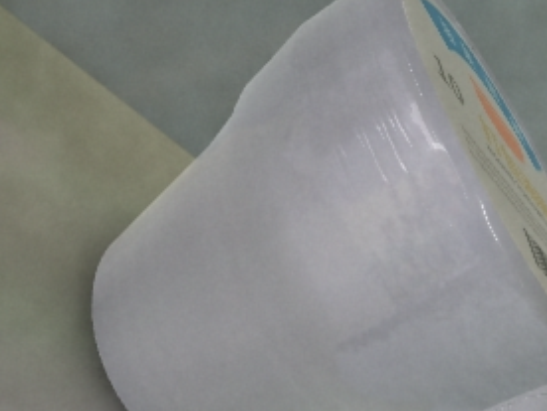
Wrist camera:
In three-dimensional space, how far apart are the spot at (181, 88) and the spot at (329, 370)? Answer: 18.8 cm
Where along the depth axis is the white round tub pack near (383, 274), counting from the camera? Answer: 16.3 cm
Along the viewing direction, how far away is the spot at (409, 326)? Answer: 16.4 cm
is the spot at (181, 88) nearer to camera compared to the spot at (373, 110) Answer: no
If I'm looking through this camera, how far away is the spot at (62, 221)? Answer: 25.4 cm
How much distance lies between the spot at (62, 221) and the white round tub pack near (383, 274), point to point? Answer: 13.2 cm
